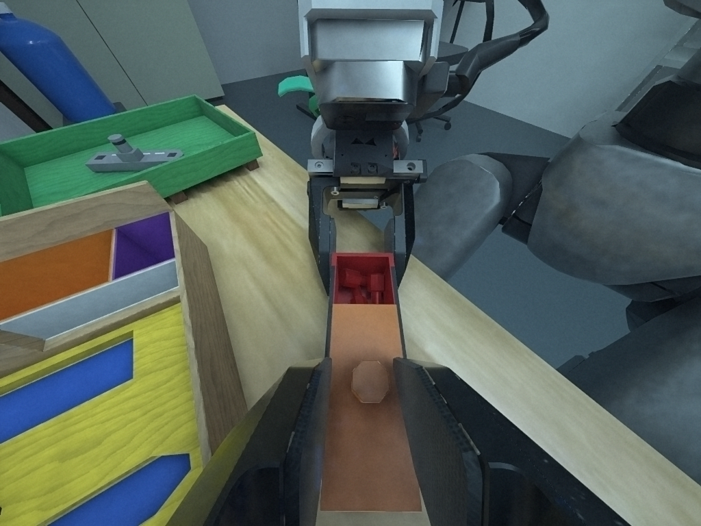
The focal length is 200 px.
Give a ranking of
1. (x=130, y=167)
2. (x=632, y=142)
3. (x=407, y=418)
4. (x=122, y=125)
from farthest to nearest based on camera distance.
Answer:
(x=122, y=125)
(x=130, y=167)
(x=632, y=142)
(x=407, y=418)

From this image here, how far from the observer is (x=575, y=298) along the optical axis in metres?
0.882

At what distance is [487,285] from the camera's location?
0.911 m

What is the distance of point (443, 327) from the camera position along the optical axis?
13.5cm

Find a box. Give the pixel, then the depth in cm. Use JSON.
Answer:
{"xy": [155, 263], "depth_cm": 14.7}

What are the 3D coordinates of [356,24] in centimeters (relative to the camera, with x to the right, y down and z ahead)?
(0.2, -8.1, 6.9)

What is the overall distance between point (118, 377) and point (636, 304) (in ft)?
1.282

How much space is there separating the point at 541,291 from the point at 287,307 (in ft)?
3.828

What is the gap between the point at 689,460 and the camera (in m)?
0.140

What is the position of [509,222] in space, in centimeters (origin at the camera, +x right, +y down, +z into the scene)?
(16.8, -4.3, 21.6)

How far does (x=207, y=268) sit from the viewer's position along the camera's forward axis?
0.478ft

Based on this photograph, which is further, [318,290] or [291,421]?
[318,290]

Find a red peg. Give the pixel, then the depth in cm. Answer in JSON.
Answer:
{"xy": [348, 274], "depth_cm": 12.8}

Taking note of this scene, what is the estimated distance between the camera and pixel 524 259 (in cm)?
99.4

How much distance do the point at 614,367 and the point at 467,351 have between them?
0.519 feet

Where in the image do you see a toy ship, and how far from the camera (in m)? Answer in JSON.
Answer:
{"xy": [105, 163], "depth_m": 0.192}

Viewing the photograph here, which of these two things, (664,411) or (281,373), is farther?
(664,411)

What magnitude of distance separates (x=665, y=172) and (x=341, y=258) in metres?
0.210

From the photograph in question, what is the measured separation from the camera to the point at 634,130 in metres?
0.144

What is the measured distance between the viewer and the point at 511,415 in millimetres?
109
